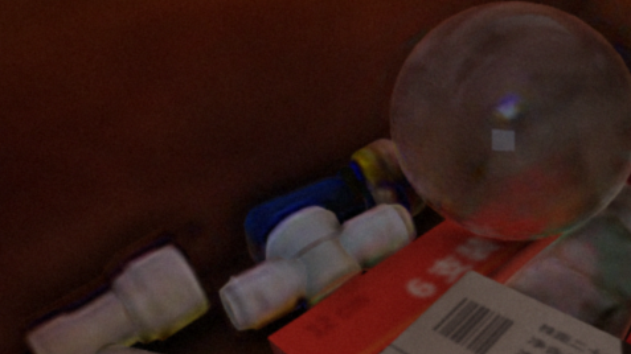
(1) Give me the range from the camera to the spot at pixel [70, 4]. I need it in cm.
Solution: The camera is 14.8 centimetres from the spot at pixel [70, 4].
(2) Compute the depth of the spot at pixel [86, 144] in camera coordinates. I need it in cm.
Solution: Approximately 16.7 centimetres.
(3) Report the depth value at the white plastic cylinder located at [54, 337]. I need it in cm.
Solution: Roughly 16.8 centimetres.
